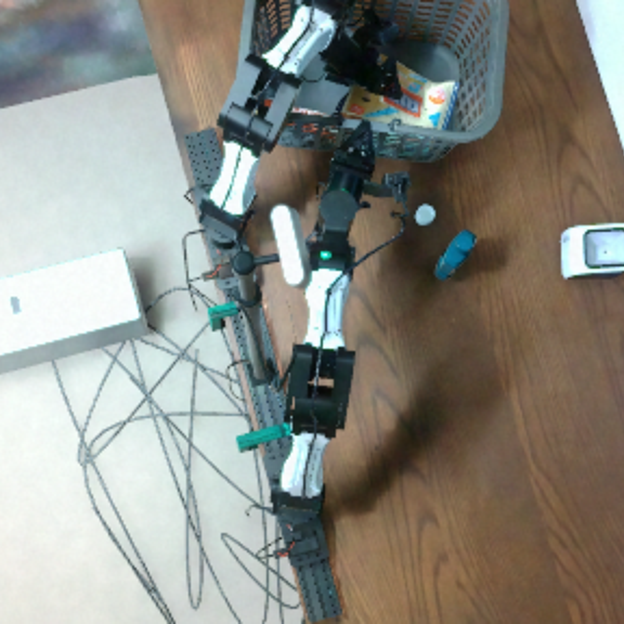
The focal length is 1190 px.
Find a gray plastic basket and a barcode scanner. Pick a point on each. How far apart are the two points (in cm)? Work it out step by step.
Gray plastic basket: pixel (421, 53), depth ~ 222.0 cm
Barcode scanner: pixel (605, 250), depth ~ 215.9 cm
Offset across the image ~ 49.8 cm
Depth offset = 222.0 - 215.9 = 6.1 cm
Straight-line distance = sqrt(offset across the image**2 + depth offset**2) = sqrt(49.8**2 + 6.1**2) = 50.2 cm
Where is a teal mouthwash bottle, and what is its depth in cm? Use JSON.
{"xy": [449, 269], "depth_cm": 208.5}
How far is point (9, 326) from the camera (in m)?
2.61
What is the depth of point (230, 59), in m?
2.22
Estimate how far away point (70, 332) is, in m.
2.61
